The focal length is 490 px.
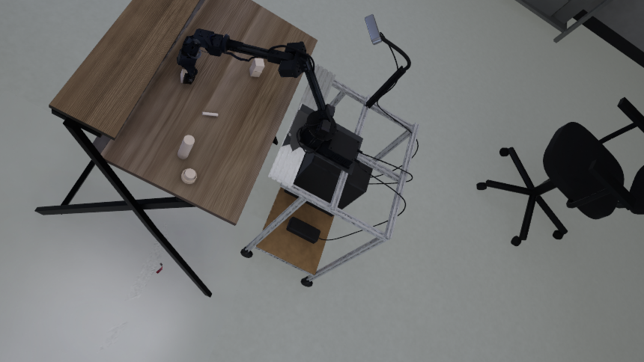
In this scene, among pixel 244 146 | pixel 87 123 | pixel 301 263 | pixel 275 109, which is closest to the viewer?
pixel 87 123

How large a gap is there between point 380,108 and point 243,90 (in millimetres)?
520

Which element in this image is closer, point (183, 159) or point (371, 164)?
point (183, 159)

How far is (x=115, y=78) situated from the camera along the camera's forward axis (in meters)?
1.23

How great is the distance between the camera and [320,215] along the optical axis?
7.029 feet

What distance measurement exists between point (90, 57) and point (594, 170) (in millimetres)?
2111

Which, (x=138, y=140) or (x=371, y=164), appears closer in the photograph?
(x=138, y=140)

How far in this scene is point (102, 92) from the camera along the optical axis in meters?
1.20

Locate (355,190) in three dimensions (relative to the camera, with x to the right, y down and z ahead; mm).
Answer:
(132, 37, 1932)

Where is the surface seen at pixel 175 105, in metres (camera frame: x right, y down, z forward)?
(-0.433, -0.225, 1.424)

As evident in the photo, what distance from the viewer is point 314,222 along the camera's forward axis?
211.5cm

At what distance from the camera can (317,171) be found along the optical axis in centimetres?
190.1

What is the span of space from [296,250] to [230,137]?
722 millimetres

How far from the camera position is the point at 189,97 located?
1455mm

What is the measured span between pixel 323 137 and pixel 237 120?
0.27 meters

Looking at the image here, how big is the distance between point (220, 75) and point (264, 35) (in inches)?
10.12

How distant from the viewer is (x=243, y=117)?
1513 mm

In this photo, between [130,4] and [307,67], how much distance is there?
526mm

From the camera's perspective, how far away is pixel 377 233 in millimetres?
1589

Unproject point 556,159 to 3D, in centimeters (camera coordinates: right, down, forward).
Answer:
(119.0, -10.8, 252.8)

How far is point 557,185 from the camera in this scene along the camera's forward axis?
8.260 ft

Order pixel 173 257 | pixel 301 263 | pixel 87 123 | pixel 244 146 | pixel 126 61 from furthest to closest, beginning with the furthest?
pixel 301 263, pixel 173 257, pixel 244 146, pixel 126 61, pixel 87 123

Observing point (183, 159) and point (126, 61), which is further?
point (183, 159)
